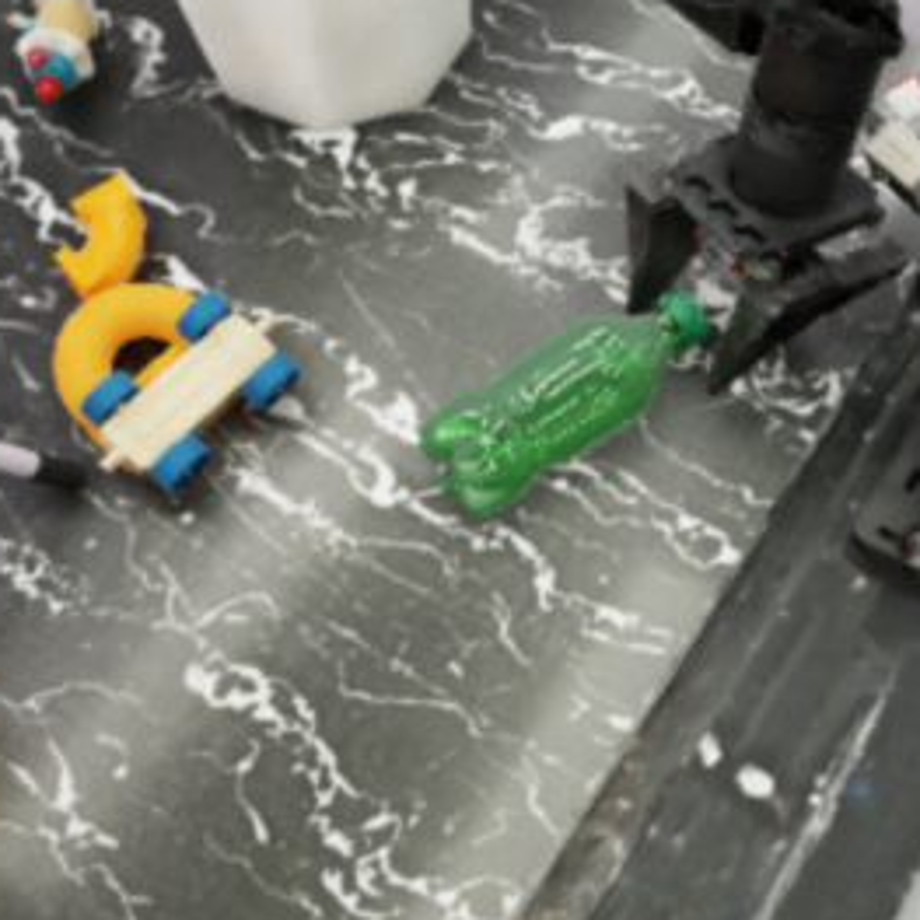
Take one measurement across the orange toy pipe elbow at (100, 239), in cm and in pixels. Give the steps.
True span ≈ 5.4 cm
Endpoints: (58, 262), (142, 219)
Apparent span = √((142 - 58)² + (262 - 219)²) = 94 px
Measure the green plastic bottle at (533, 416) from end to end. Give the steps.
True span ≈ 15.0 cm
Endpoints: (441, 474), (685, 322)
Apparent span = √((685 - 441)² + (474 - 322)²) = 287 px
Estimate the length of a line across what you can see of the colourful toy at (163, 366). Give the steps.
True span ≈ 9.7 cm
Endpoints: (90, 433), (230, 307)
Apparent span = √((230 - 90)² + (433 - 307)²) = 188 px
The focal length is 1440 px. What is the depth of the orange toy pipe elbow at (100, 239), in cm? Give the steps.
Depth = focal length · true span / apparent span = 1440 · 5.4 / 94 = 82.7 cm
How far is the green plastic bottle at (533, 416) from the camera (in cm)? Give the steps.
Depth = focal length · true span / apparent span = 1440 · 15.0 / 287 = 75.3 cm
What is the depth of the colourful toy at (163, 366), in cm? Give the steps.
Depth = focal length · true span / apparent span = 1440 · 9.7 / 188 = 74.3 cm
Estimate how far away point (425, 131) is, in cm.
87.0
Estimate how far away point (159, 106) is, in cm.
87.5
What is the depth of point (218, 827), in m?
0.675
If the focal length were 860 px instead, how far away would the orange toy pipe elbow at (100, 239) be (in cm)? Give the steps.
Depth = focal length · true span / apparent span = 860 · 5.4 / 94 = 49.4 cm
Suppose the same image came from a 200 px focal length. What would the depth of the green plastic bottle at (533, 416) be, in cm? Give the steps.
Depth = focal length · true span / apparent span = 200 · 15.0 / 287 = 10.5 cm
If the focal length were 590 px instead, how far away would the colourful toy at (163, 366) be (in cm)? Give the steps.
Depth = focal length · true span / apparent span = 590 · 9.7 / 188 = 30.4 cm
